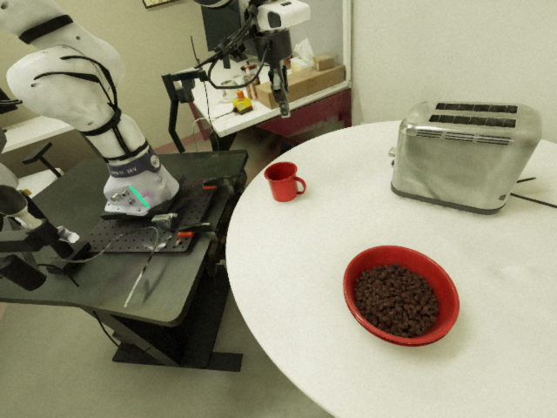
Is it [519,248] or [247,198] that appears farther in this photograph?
[247,198]

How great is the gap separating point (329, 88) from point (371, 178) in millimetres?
827

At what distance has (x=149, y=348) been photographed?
959 millimetres

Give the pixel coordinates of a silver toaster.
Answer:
(461, 146)

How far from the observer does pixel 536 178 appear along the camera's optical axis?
581mm

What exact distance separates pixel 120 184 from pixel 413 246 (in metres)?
0.73

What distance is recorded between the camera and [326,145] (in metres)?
0.88

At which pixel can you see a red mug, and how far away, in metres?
[278, 185], 0.649 metres

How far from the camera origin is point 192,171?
37.34 inches

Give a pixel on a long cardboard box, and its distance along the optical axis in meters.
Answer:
[315, 79], 1.252 meters

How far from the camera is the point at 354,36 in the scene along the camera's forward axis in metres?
1.21

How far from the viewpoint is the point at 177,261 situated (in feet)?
2.04

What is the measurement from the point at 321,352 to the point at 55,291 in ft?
2.12

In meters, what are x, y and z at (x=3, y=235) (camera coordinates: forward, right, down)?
(0.324, -0.362, 0.035)

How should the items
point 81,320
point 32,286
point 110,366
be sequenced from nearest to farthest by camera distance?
1. point 32,286
2. point 110,366
3. point 81,320

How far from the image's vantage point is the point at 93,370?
120.6 cm

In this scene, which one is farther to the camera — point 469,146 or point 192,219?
point 192,219

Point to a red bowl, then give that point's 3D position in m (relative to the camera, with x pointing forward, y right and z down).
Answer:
(421, 262), at (0.421, 0.245, 0.092)

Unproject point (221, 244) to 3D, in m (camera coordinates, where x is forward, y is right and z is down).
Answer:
(0.683, -0.158, 0.098)

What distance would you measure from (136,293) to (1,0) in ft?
1.89

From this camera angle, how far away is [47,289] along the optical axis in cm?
60.6
